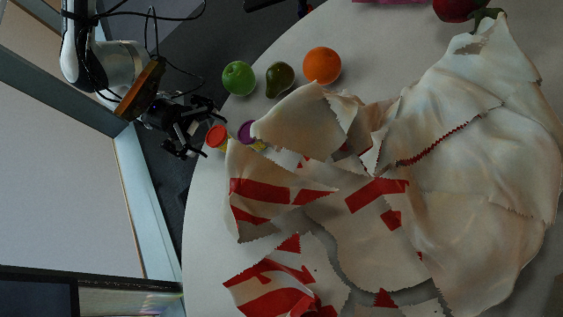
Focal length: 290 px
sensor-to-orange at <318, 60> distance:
0.545 meters
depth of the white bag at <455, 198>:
0.316 meters
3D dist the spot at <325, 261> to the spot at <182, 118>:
0.425 meters
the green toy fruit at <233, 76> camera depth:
0.641 meters
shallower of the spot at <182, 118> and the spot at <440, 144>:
the spot at <440, 144>
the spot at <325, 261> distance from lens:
0.413 meters
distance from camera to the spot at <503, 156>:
0.301 meters
